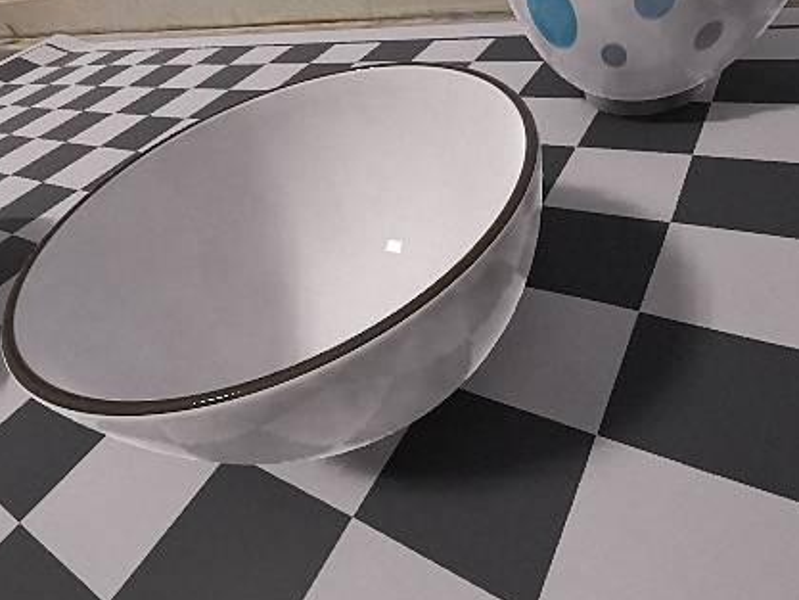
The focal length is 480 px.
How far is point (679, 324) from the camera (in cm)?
13.0
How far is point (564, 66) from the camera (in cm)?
18.6
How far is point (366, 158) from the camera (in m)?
0.153
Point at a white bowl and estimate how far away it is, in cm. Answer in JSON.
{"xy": [274, 315], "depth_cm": 14.5}
